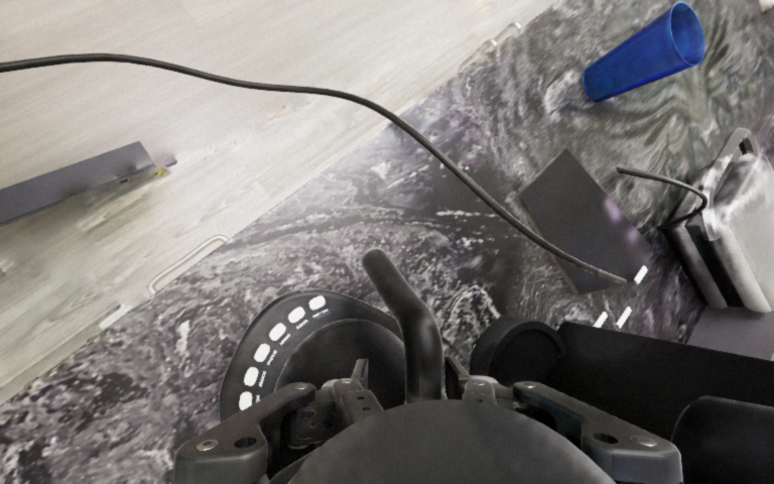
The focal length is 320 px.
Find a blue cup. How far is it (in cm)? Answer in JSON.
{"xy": [643, 64], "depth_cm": 42.6}
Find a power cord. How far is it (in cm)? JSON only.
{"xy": [473, 186], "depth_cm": 34.1}
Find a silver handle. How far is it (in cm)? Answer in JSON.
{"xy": [201, 247], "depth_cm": 40.8}
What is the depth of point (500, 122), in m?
0.437
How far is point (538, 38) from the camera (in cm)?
47.4
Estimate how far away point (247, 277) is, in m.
0.307
